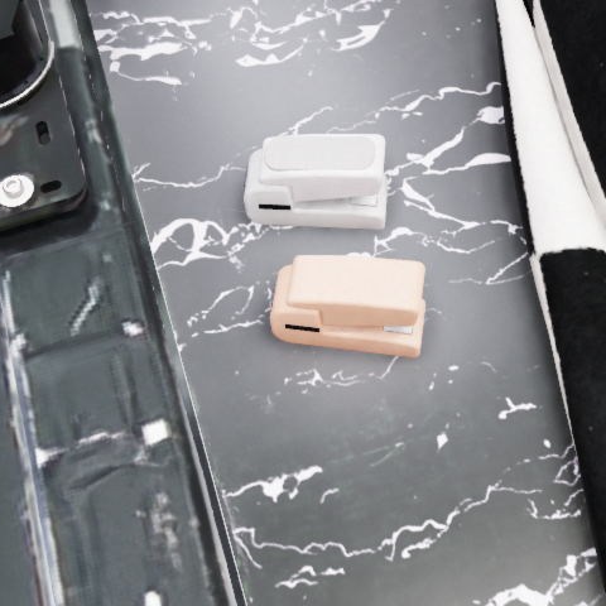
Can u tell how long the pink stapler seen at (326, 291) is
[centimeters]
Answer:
6.8 cm
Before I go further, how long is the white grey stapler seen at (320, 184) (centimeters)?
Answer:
6.9 cm
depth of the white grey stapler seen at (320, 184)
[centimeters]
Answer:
49.4 cm
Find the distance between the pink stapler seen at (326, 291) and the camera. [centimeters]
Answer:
45.9 cm
